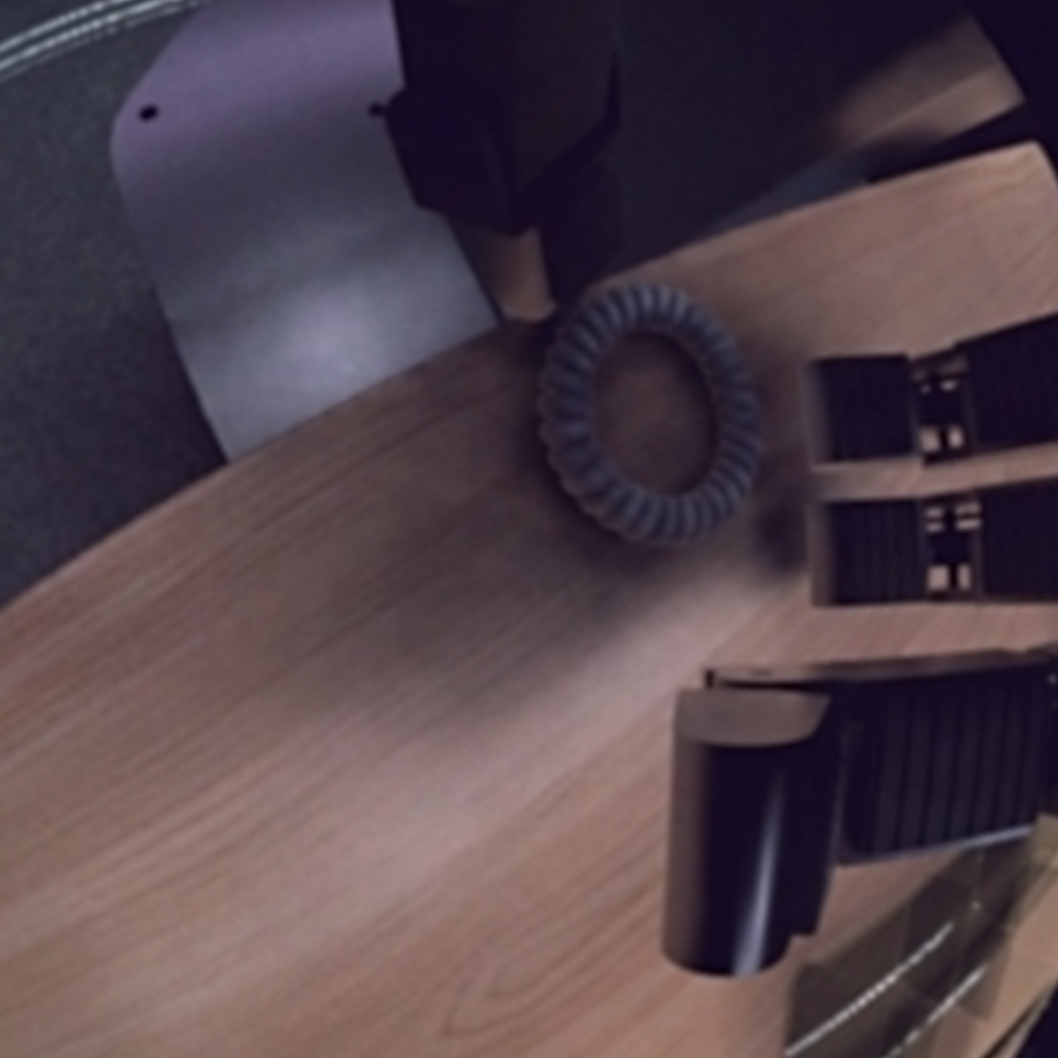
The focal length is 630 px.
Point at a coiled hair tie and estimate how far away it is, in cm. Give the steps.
Pixel: (612, 305)
Edges: (650, 286), (650, 543)
Apparent size = 543 - 286 = 257 px
True size: about 5.1 cm
Depth = focal length * true size / apparent size = 630 * 5.1 / 257 = 12.5 cm
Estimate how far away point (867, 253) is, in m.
0.173
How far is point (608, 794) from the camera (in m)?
0.118
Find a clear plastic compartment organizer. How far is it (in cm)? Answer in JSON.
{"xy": [867, 1052], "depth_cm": 10.8}
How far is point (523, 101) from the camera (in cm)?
6.3
